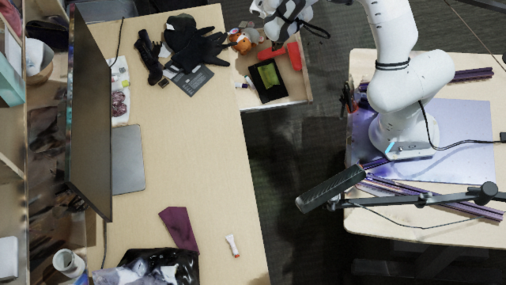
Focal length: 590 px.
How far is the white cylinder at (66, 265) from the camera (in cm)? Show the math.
True size ≈ 6.7 cm
Opposite edges: (61, 273), (75, 254)
Size in the image = √((75 - 61)² + (273 - 254)²) = 24 px
Distance = focal length × true size / size in the image = 590 × 6.7 / 24 = 164.7 cm
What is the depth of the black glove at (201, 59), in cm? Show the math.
True size ≈ 27.4 cm
Opposite edges: (177, 86), (226, 32)
Size in the image = √((226 - 177)² + (86 - 32)²) = 73 px
Distance = focal length × true size / size in the image = 590 × 27.4 / 73 = 221.5 cm
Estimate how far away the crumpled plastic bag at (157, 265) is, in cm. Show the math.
True size ≈ 25.5 cm
Opposite edges: (117, 265), (199, 265)
Size in the image = 199 - 117 = 82 px
Distance = focal length × true size / size in the image = 590 × 25.5 / 82 = 183.5 cm
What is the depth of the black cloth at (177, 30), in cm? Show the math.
True size ≈ 10.3 cm
Opposite edges: (166, 24), (191, 39)
Size in the image = √((191 - 166)² + (39 - 24)²) = 29 px
Distance = focal length × true size / size in the image = 590 × 10.3 / 29 = 209.6 cm
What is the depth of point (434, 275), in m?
2.347
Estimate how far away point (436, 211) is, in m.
1.820
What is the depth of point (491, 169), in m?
1.856
